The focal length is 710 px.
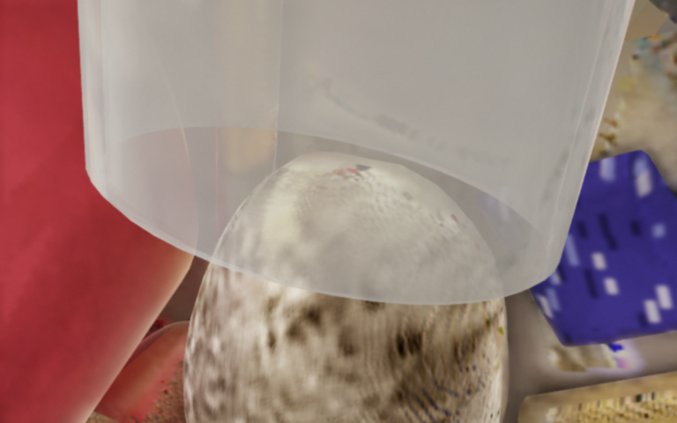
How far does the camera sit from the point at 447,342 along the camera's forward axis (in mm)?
119

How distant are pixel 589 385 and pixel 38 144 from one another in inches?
4.60

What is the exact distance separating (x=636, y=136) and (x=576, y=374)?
55 mm

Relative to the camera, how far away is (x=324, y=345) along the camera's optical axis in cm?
12.0

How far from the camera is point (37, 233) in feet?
0.376

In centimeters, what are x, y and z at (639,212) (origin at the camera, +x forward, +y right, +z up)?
(12.0, 5.1, 0.0)

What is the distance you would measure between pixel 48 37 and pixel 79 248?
0.121ft

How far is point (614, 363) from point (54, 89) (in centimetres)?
11.8

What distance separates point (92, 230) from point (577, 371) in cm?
10.1

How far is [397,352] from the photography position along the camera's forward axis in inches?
4.64

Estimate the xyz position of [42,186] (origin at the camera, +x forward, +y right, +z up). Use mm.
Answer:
(116, -49, 4)

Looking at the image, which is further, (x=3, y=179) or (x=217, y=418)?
(x=217, y=418)

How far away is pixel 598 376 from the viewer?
0.478 feet

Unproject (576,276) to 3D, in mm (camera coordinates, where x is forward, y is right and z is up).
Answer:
(132, 44, -12)

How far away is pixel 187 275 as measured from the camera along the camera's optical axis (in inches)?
7.78

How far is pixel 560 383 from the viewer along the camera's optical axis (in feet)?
0.496

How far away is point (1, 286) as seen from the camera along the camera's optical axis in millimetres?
108

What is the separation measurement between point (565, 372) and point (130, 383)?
102 millimetres

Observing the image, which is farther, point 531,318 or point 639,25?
point 531,318

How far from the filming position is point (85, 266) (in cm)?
12.4

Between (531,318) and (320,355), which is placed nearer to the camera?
(320,355)
